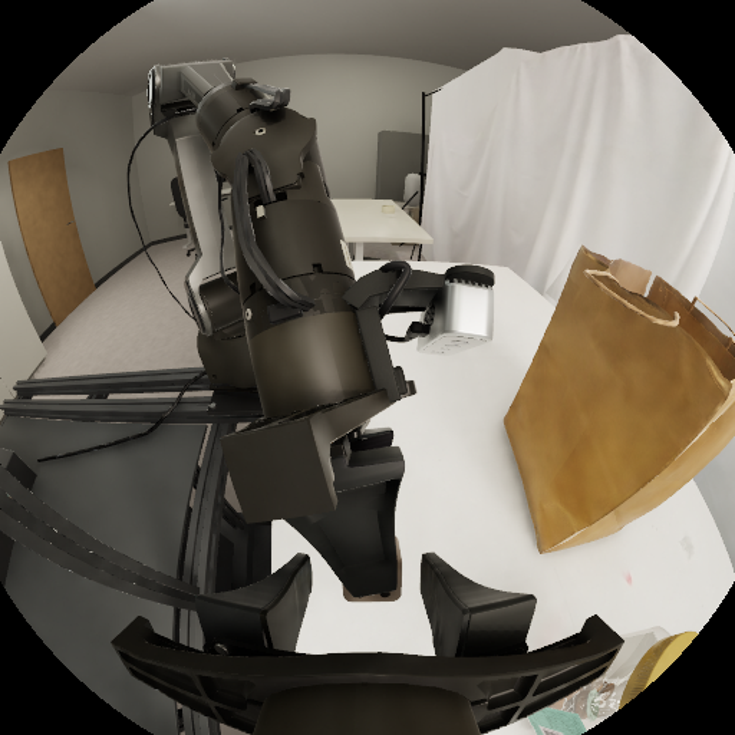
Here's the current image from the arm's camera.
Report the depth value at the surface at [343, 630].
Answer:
approximately 19.3 cm
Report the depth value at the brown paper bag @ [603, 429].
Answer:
approximately 19.2 cm
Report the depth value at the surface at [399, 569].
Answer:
approximately 11.5 cm
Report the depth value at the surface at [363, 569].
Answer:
approximately 10.8 cm
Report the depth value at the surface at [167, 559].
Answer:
approximately 23.1 cm
